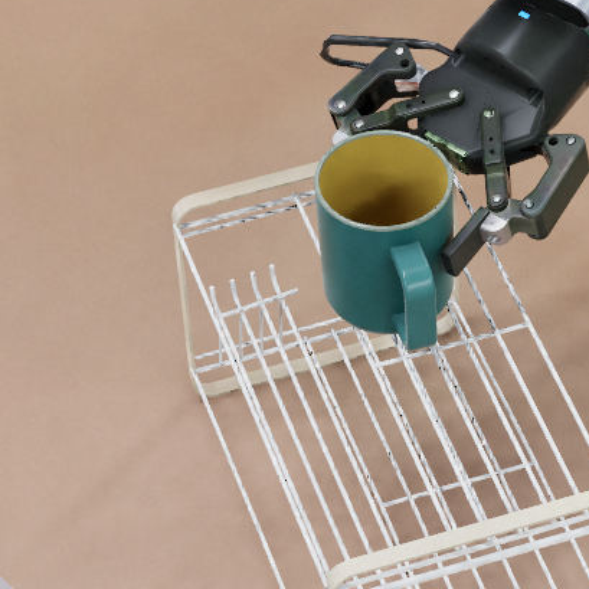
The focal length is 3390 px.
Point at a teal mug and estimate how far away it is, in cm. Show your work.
Pixel: (375, 282)
Endpoints: (383, 129), (383, 334)
Size in pixels = 334 − 129 = 205 px
Actual size ≈ 11.6 cm
Depth = focal length × actual size / size in pixels = 3390 × 11.6 / 205 = 191.8 cm
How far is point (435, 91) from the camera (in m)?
1.95
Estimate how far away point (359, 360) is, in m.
2.13
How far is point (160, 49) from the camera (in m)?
2.34
